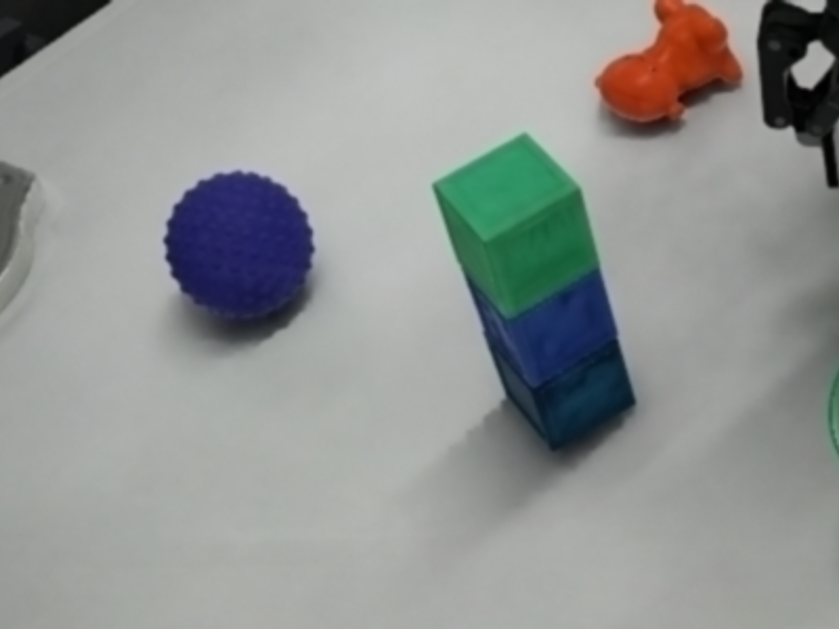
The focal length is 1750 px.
The image puts the green block at 550,242 at a depth of 83.9 centimetres.
The dark blue block at 548,411 has a depth from the camera of 91.6 centimetres.
A grasp on the purple ball at 244,273 requires a jaw opening of about 8.4 centimetres.
